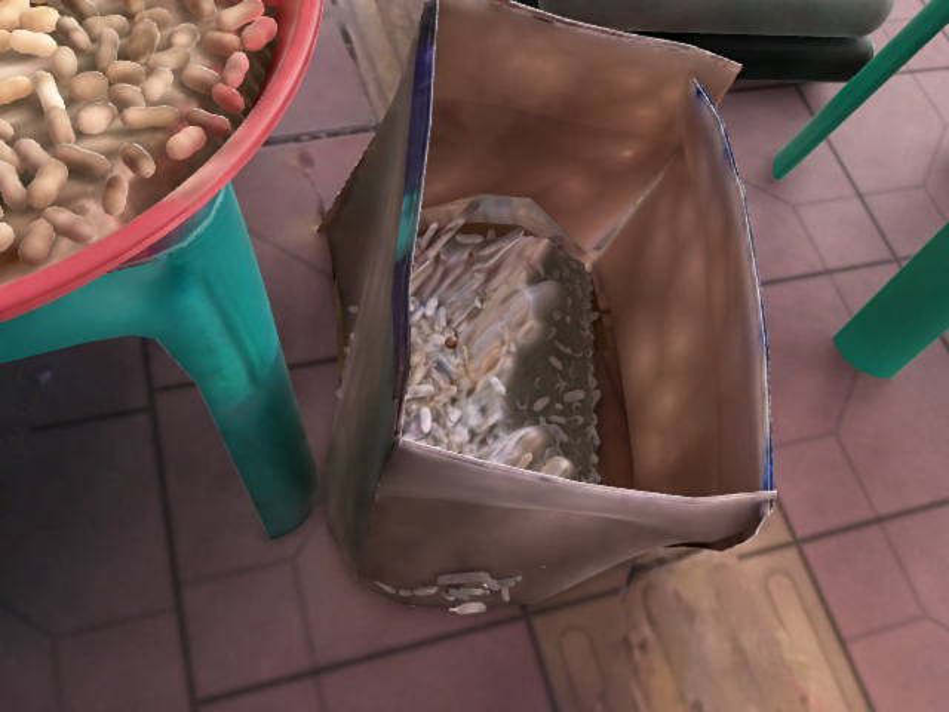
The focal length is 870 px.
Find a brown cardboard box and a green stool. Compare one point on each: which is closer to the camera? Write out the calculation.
Brown cardboard box: at (708, 414), depth ~ 77.4 cm
Green stool: at (872, 340), depth ~ 100.3 cm
Comparison: 77.4 < 100.3
Answer: brown cardboard box
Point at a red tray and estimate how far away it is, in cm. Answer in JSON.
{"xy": [21, 295], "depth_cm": 38.0}
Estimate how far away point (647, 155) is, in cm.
91.4
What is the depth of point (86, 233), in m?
0.41
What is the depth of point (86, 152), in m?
0.43
